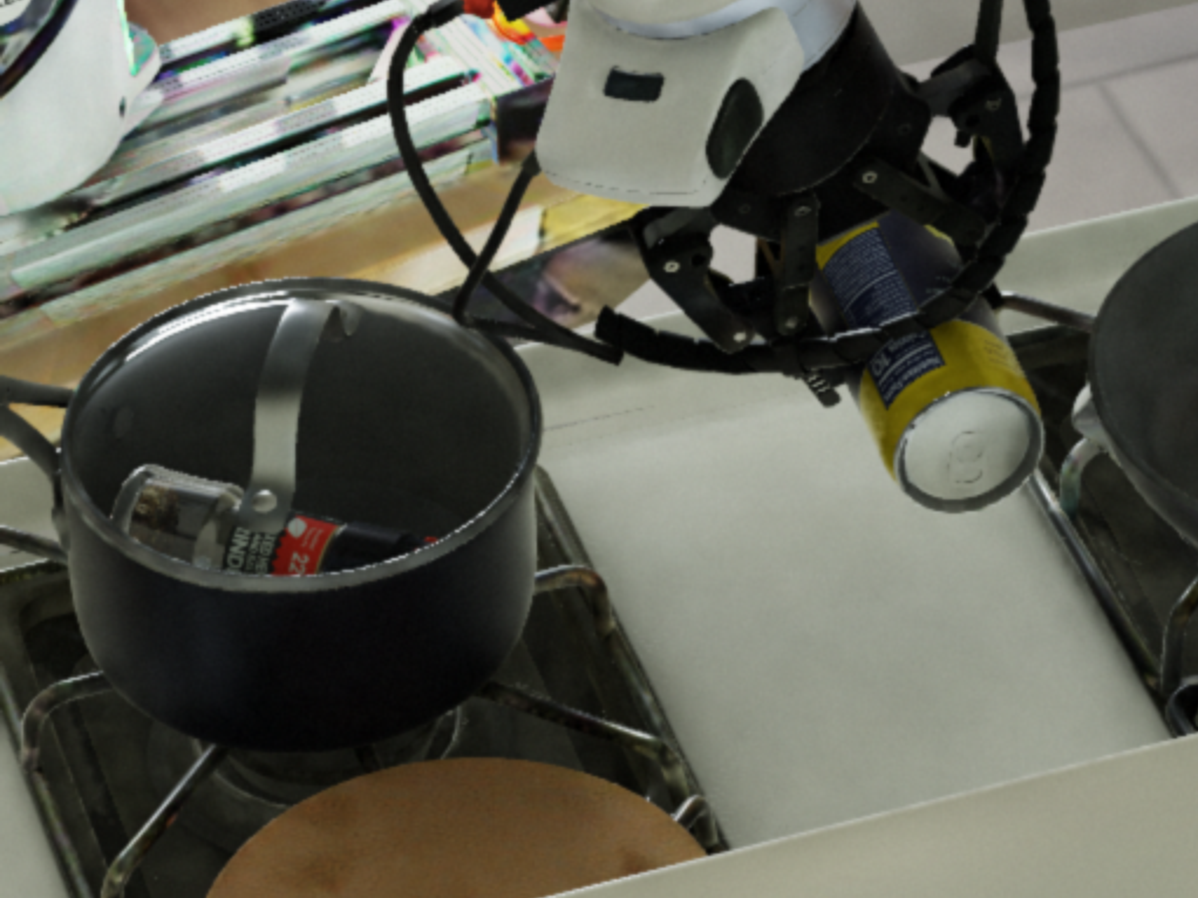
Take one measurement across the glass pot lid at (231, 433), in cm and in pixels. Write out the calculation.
Physical size ≈ 16.8 cm
Opposite edges: (60, 433), (543, 433)
Size in the image = 543 - 60 = 483 px
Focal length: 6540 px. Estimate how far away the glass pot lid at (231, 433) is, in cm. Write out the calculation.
Distance = focal length × physical size / size in the image = 6540 × 16.8 / 483 = 227.5 cm
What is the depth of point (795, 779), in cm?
232.6
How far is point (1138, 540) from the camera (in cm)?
247.0
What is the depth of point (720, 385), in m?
2.505
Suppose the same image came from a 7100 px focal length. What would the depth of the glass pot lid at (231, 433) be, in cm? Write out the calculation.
Distance = focal length × physical size / size in the image = 7100 × 16.8 / 483 = 247.0 cm
